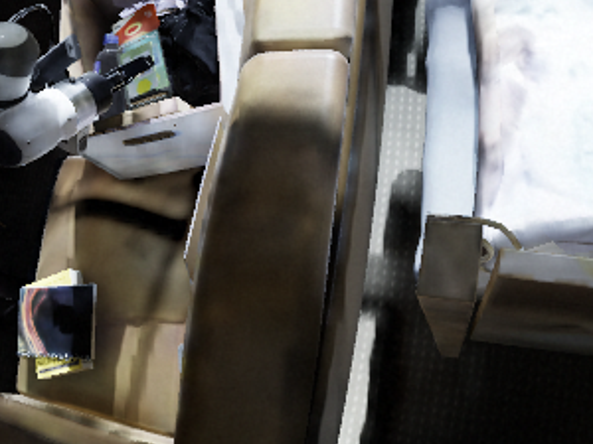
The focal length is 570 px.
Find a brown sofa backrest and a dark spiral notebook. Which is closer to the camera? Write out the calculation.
Brown sofa backrest: at (246, 223), depth: about 63.9 cm
Dark spiral notebook: at (42, 322), depth: about 114.5 cm
Compare the depths: 63.9 < 114.5
Closer: brown sofa backrest
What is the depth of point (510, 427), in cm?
122.7
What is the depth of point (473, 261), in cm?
38.0
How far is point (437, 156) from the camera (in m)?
0.717
